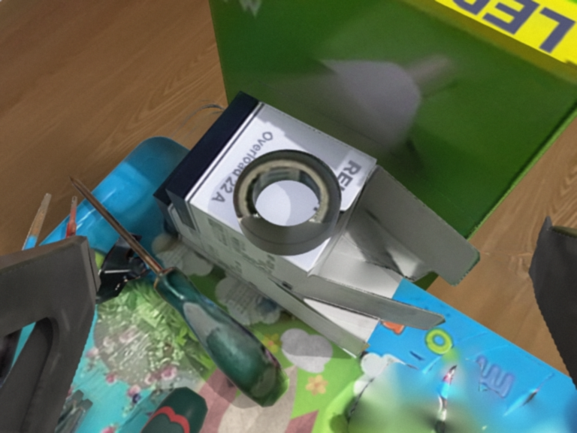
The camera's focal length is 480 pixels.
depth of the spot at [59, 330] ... 3 inches
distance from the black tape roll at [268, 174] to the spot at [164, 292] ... 5 inches
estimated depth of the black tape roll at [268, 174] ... 10 inches
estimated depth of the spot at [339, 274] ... 11 inches
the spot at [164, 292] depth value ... 12 inches
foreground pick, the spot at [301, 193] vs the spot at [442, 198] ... The spot at [301, 193]
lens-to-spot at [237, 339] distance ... 11 inches
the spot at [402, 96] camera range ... 11 inches
